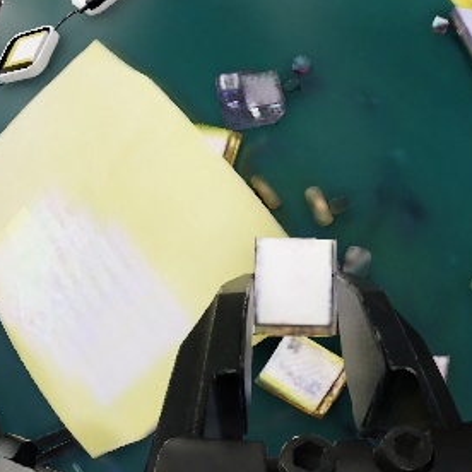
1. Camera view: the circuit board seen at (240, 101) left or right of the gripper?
Left, that's it.
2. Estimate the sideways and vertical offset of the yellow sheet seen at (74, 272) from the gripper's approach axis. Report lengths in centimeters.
Go 10.2 centimeters left and 1.9 centimeters down.
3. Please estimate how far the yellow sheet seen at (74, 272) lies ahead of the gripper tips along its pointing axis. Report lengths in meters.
Close to 0.025 meters.
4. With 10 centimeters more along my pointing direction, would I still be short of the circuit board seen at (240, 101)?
no
